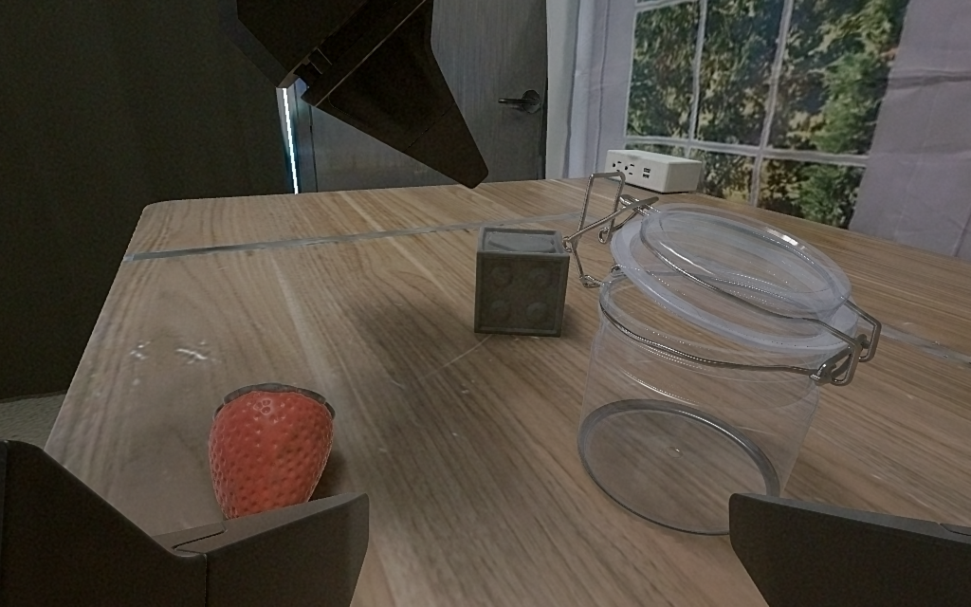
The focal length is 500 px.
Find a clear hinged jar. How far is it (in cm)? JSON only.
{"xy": [726, 372], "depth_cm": 14.7}
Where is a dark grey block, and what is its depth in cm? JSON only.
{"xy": [507, 287], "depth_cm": 29.9}
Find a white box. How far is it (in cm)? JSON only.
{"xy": [637, 172], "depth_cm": 77.6}
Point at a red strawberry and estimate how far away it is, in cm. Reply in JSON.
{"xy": [253, 473], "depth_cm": 16.1}
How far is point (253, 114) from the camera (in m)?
1.590
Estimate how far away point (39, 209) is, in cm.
143.3
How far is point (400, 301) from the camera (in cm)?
35.2
